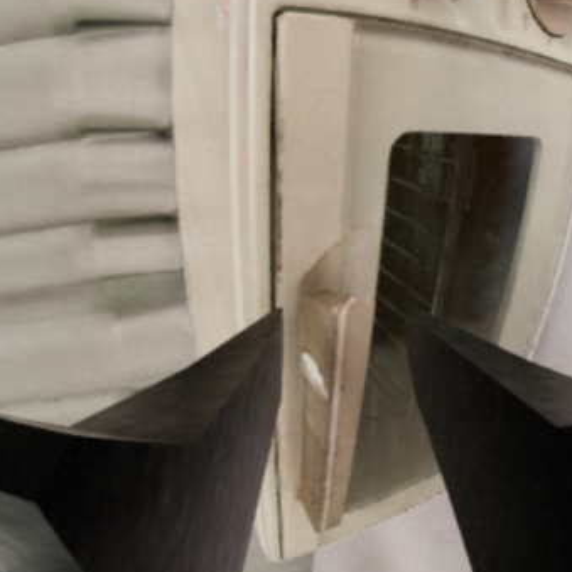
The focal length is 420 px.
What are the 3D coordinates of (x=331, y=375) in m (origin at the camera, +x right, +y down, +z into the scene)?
(0.014, 0.028, 0.125)

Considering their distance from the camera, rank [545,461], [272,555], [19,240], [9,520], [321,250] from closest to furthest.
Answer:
1. [9,520]
2. [545,461]
3. [321,250]
4. [272,555]
5. [19,240]

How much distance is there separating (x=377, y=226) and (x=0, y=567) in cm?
13.2

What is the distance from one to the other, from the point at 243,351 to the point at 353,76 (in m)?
0.084

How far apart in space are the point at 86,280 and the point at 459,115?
39.5 cm

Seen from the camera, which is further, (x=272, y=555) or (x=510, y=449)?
(x=272, y=555)

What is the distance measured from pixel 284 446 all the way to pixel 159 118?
31.7cm

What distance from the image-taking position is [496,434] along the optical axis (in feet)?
0.178

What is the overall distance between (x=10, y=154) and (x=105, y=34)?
0.144m

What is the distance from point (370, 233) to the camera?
13.6 centimetres

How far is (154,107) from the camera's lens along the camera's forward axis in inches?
13.72

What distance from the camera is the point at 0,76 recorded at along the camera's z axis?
0.915 ft

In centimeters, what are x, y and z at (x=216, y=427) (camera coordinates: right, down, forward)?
(-0.9, 1.8, 5.0)

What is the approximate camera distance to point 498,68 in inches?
4.84

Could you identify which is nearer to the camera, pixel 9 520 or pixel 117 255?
pixel 9 520

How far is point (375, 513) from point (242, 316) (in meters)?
0.189

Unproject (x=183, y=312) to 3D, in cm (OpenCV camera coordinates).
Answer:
(-12.0, 3.2, 47.5)

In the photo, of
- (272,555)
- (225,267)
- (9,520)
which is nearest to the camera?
(9,520)

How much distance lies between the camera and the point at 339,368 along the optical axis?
12.5cm

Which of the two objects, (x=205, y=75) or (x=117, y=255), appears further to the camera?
(x=117, y=255)

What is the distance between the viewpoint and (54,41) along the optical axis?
0.290 metres

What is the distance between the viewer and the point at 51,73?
0.297 metres

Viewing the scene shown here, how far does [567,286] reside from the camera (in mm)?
221
